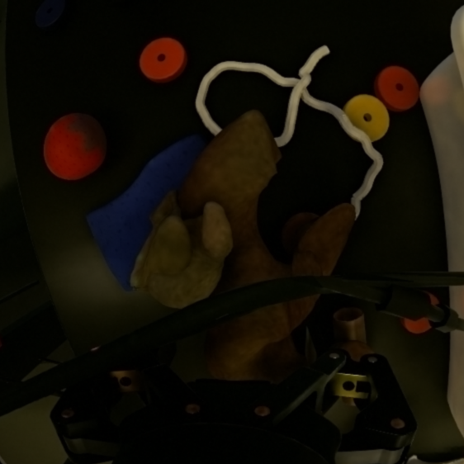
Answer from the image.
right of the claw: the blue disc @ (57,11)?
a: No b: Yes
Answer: a
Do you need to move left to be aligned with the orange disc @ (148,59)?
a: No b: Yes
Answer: b
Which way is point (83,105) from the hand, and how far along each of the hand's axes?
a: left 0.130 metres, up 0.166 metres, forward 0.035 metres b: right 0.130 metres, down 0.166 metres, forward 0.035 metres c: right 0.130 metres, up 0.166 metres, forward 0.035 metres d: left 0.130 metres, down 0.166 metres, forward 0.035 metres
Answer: a
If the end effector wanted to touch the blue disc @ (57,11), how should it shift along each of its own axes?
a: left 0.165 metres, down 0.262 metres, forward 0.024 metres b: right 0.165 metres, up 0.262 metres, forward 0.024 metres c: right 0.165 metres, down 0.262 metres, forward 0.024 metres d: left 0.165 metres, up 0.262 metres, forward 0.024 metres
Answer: d
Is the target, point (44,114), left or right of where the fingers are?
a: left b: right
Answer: a
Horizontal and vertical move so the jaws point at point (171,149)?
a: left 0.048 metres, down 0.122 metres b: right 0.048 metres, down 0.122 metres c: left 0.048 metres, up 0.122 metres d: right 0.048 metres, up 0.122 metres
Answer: c
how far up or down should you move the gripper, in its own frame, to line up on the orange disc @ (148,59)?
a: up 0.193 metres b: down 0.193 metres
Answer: a
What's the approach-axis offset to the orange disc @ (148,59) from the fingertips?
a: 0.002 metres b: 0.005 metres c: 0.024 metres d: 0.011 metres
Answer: c
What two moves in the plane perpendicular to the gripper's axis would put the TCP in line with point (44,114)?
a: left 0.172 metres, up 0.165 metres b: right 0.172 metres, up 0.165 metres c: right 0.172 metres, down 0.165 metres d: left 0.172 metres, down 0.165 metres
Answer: a
